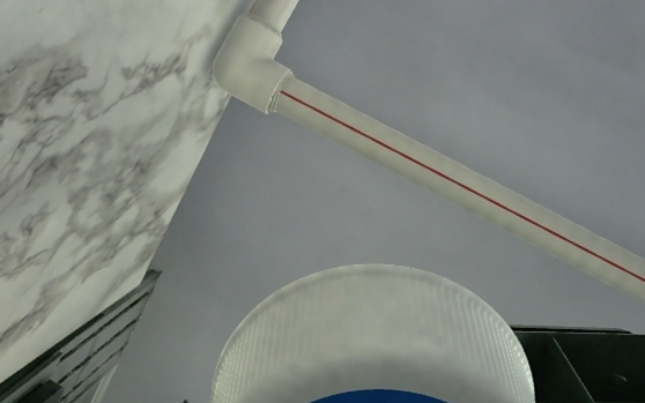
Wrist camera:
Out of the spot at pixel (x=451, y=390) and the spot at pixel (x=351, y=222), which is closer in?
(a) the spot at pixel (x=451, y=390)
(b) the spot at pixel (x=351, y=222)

a

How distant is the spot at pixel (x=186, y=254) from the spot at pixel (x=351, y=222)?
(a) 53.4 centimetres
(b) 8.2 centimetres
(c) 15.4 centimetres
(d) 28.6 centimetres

c

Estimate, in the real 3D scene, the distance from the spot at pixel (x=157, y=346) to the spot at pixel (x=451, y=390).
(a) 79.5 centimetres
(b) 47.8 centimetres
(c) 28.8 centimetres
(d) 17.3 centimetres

a

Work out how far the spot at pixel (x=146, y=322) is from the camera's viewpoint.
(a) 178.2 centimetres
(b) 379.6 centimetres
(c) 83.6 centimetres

c

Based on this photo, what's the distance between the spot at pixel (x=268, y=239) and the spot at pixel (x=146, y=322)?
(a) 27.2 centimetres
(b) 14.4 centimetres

b

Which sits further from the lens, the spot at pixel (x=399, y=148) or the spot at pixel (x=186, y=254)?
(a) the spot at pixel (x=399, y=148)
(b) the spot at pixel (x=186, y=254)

b

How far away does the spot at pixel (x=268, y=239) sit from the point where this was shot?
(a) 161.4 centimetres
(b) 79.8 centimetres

b

